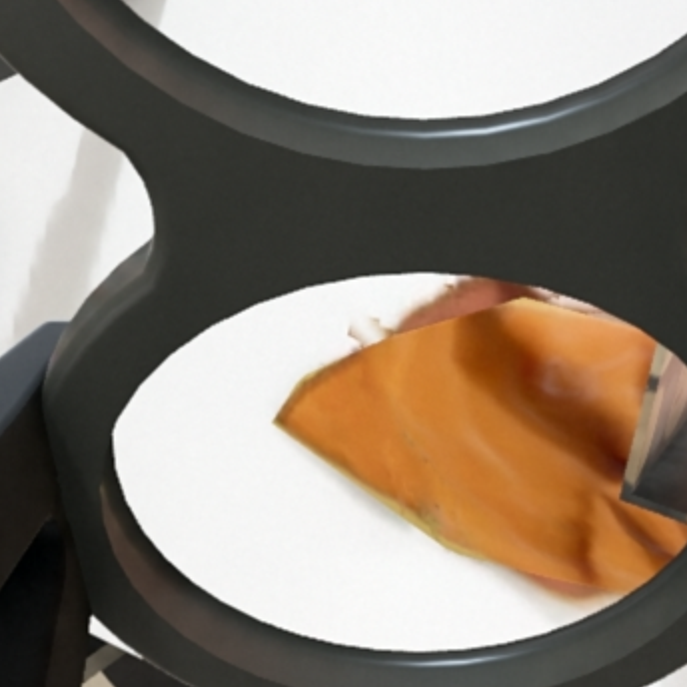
* **distance camera to the ring strip @ (562, 164):** 75 mm.
* **depth to the spot at pixel (586, 278):** 80 mm.
* **d(the spot at pixel (586, 278), the ring strip @ (562, 164)):** 8 mm.
* **the spot at pixel (474, 200) camera distance:** 76 mm.
* **camera-to-spot at pixel (144, 326) distance:** 84 mm.
* **viewer distance to the spot at pixel (274, 234):** 79 mm.
* **depth of the spot at pixel (184, 240):** 79 mm.
* **the spot at pixel (586, 260) distance to camera:** 79 mm.
